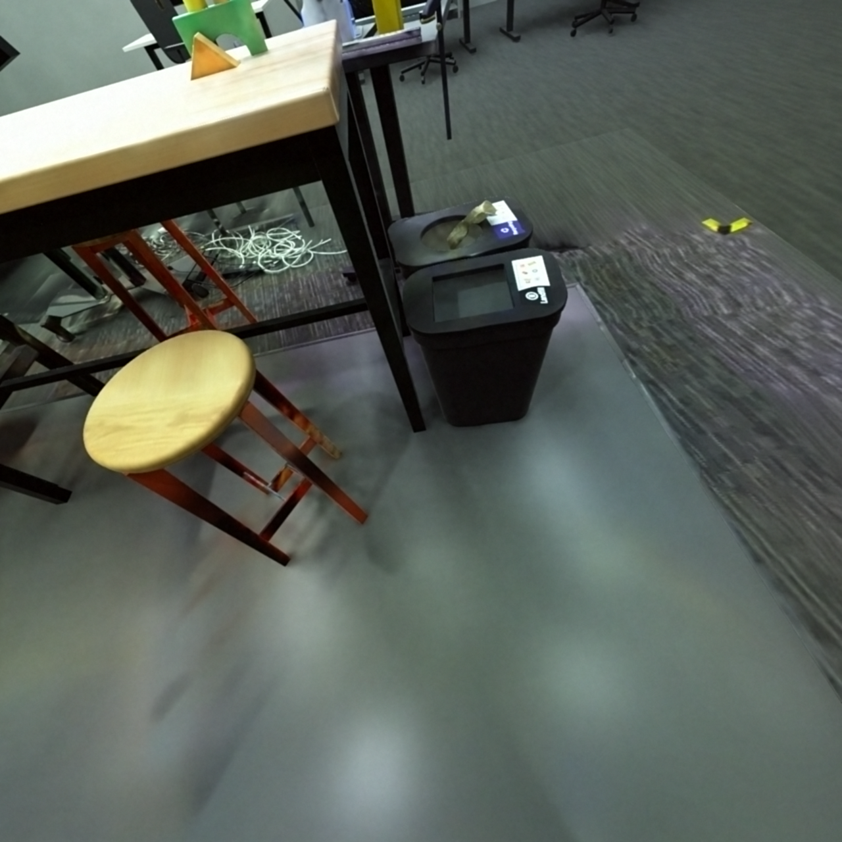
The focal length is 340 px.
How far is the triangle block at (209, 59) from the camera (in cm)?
63.8
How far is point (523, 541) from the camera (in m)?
0.998
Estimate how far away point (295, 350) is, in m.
1.628
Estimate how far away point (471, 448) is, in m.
1.190
